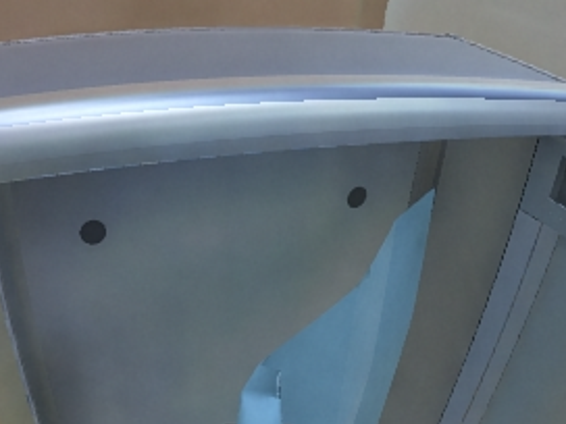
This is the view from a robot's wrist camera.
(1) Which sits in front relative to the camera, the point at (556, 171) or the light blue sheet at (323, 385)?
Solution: The light blue sheet at (323, 385)
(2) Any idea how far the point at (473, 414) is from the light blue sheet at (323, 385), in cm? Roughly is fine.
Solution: Approx. 12 centimeters
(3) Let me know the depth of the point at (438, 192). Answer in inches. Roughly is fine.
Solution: Approx. 10 inches
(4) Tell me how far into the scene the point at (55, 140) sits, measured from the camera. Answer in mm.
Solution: Approx. 98 millimeters
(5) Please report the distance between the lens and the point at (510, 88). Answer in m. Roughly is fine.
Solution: Approx. 0.15 meters
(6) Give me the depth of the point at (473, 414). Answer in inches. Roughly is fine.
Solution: Approx. 8 inches
